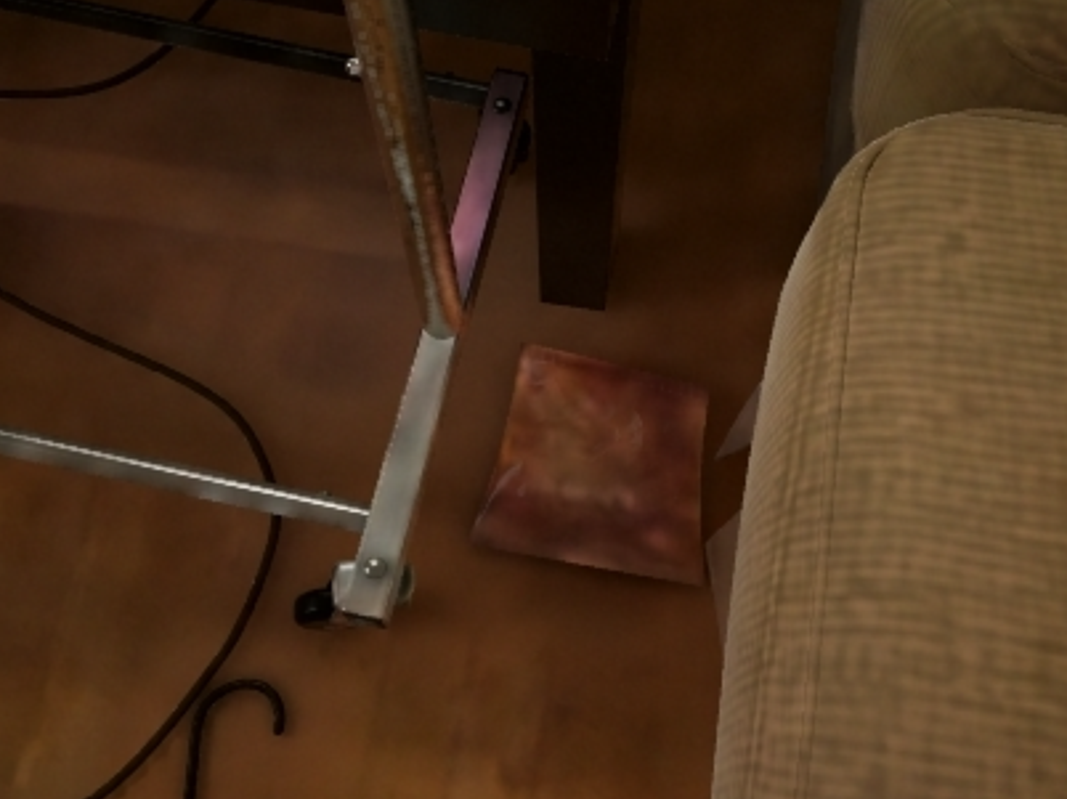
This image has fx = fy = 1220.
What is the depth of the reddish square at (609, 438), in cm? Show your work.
Physical size ≈ 13.3 cm
Endpoints: (585, 565), (624, 366)
Size in the image = √((624 - 585)² + (565 - 366)²) = 203 px
Depth = focal length × physical size / size in the image = 1220 × 13.3 / 203 = 79.9 cm
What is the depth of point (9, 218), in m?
0.877
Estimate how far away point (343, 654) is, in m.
0.781
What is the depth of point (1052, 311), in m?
0.361
